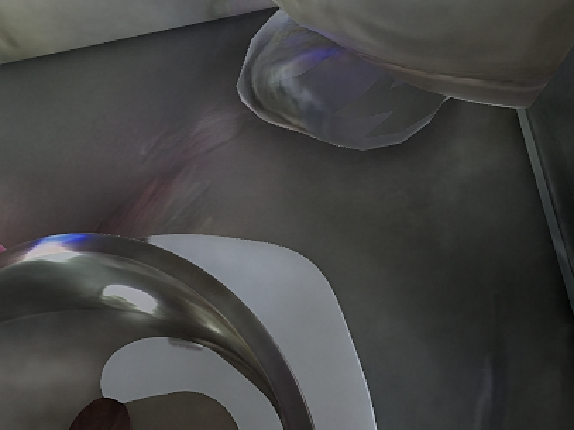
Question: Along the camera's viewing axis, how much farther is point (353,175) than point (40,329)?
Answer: 69 millimetres

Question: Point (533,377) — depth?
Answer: 213 millimetres

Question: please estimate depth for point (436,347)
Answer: 228 millimetres

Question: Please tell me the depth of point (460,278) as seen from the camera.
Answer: 242 millimetres

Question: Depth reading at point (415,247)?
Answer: 255 millimetres

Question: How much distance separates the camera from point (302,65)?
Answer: 247 millimetres

